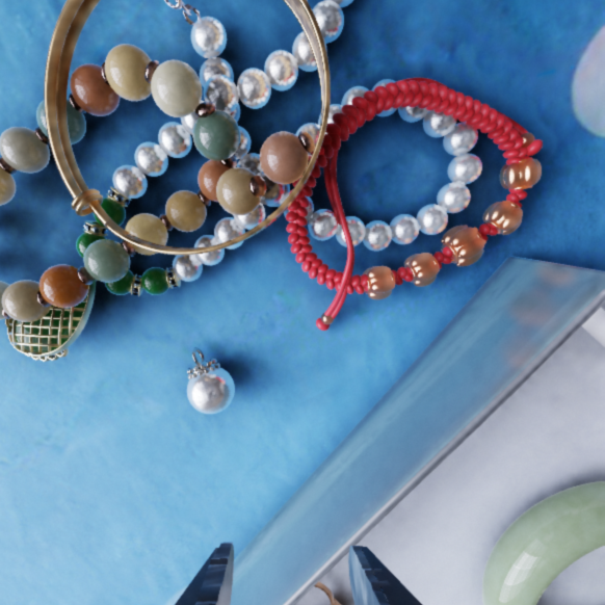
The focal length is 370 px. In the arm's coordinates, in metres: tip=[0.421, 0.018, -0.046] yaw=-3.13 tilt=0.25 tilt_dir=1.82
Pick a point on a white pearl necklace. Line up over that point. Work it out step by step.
White pearl necklace: at (215, 83)
Going straight down, the gripper lands at: (273, 406)
Gap right in the image ≈ -0.013 m
Gap up in the image ≈ 0.088 m
Image right, in the arm's axes = (cos(yaw), sin(yaw)) = (cos(-3.13), sin(-3.13)) = (-1.000, -0.012)
Image up, in the arm's axes = (-sin(yaw), cos(yaw)) = (0.012, -1.000)
Move = gap right × image right + gap up × image up = -0.013 × (-1.000, -0.012) + 0.088 × (0.012, -1.000) = (0.014, -0.088) m
New position = tip + move = (0.421, 0.018) + (0.014, -0.088) = (0.435, -0.070) m
Distance to move = √(0.014² + (-0.088)²) = 0.089 m
Lined up to begin with (within 0.02 m)? 0.089 ≥ 0.02, so no
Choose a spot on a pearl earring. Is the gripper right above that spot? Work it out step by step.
Pearl earring: at (213, 392)
Going straight down, the gripper lands at: (273, 406)
Gap right in the image ≈ -0.017 m
Gap up in the image ≈ 0.013 m
Image right, in the arm's axes = (cos(yaw), sin(yaw)) = (cos(-3.13), sin(-3.13)) = (-1.000, -0.012)
Image up, in the arm's axes = (-sin(yaw), cos(yaw)) = (0.012, -1.000)
Move = gap right × image right + gap up × image up = -0.017 × (-1.000, -0.012) + 0.013 × (0.012, -1.000) = (0.017, -0.013) m
New position = tip + move = (0.421, 0.018) + (0.017, -0.013) = (0.438, 0.005) m
Distance to move = √(0.017² + (-0.013)²) = 0.021 m
Lined up (within 0.02 m)? 0.021 ≥ 0.02, so no
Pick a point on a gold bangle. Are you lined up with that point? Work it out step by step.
Gold bangle: at (53, 110)
Going straight down, the gripper lands at: (273, 406)
Gap right in the image ≈ -0.048 m
Gap up in the image ≈ 0.083 m
Image right, in the arm's axes = (cos(yaw), sin(yaw)) = (cos(-3.13), sin(-3.13)) = (-1.000, -0.012)
Image up, in the arm's axes = (-sin(yaw), cos(yaw)) = (0.012, -1.000)
Move = gap right × image right + gap up × image up = -0.048 × (-1.000, -0.012) + 0.083 × (0.012, -1.000) = (0.049, -0.082) m
New position = tip + move = (0.421, 0.018) + (0.049, -0.082) = (0.470, -0.064) m
Distance to move = √(0.049² + (-0.082)²) = 0.096 m
Lined up (within 0.02 m)? 0.096 ≥ 0.02, so no
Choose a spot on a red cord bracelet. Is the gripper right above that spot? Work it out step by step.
Red cord bracelet: at (507, 137)
Going straight down, the gripper lands at: (273, 406)
Gap right in the image ≈ 0.060 m
Gap up in the image ≈ 0.079 m
Image right, in the arm's axes = (cos(yaw), sin(yaw)) = (cos(-3.13), sin(-3.13)) = (-1.000, -0.012)
Image up, in the arm's axes = (-sin(yaw), cos(yaw)) = (0.012, -1.000)
Move = gap right × image right + gap up × image up = 0.060 × (-1.000, -0.012) + 0.079 × (0.012, -1.000) = (-0.059, -0.080) m
New position = tip + move = (0.421, 0.018) + (-0.059, -0.080) = (0.362, -0.062) m
Distance to move = √((-0.059)² + (-0.080)²) = 0.099 m
Lined up (within 0.02 m)? 0.099 ≥ 0.02, so no
